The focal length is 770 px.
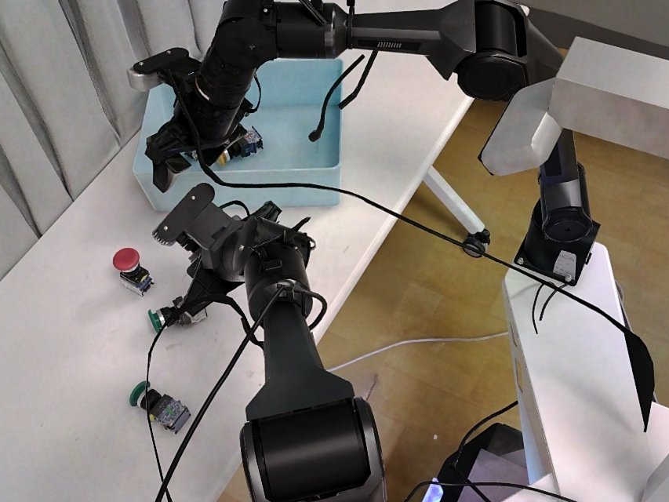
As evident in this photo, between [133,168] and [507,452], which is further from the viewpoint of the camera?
[507,452]

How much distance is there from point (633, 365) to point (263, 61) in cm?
51.7

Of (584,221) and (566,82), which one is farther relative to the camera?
(584,221)

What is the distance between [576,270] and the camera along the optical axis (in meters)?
1.05

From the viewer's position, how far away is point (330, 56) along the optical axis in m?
0.79

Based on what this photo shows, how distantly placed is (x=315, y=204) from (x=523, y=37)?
48.8 centimetres

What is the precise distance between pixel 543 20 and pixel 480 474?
87.9 centimetres

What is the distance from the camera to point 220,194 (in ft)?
3.90

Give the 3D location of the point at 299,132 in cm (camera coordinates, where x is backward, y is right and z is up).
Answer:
(-130.2, -5.9, 20.1)

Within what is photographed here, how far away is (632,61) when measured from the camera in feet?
1.51

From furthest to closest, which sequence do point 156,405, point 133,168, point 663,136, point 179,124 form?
point 133,168 → point 156,405 → point 179,124 → point 663,136

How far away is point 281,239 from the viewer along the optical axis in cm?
71.8

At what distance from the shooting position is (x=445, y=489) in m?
1.53

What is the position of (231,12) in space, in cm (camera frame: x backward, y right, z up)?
(-77.2, -10.3, 24.0)

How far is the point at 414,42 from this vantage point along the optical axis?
0.77 meters

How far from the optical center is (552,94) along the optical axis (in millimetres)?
470

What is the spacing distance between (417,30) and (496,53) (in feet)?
0.27

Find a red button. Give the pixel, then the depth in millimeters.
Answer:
(130, 271), 1098 millimeters
